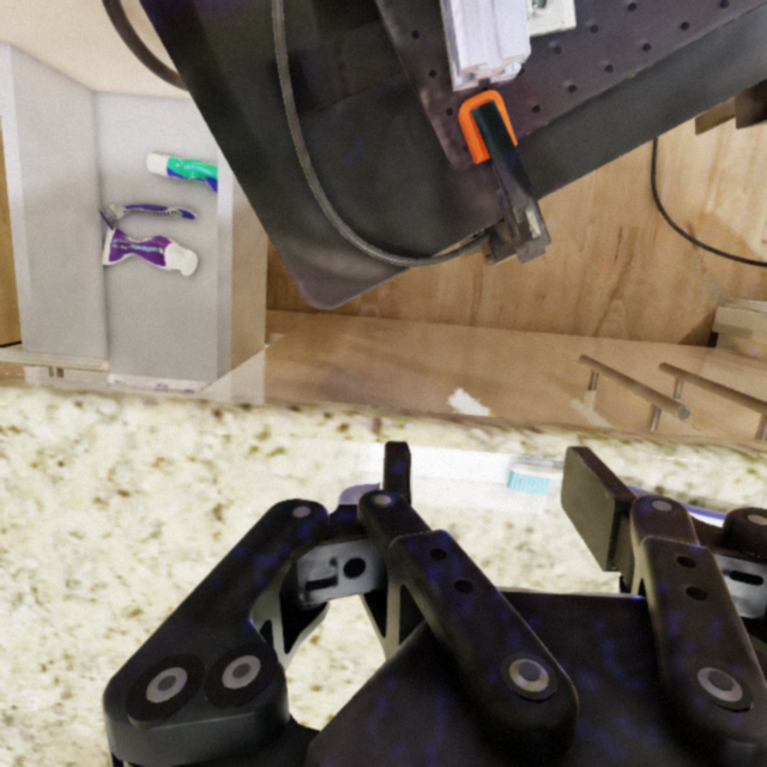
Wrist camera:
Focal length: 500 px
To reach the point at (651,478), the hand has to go right.
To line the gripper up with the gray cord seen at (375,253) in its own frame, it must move 6.6 cm up.
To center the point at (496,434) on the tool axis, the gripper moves 2.8 cm right and 3.2 cm down.
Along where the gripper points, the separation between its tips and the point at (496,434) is 10.9 cm.
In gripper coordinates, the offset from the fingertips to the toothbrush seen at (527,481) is 4.3 cm right, 5.1 cm down and 9.2 cm forward.
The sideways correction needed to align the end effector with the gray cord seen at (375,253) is 4.3 cm left.
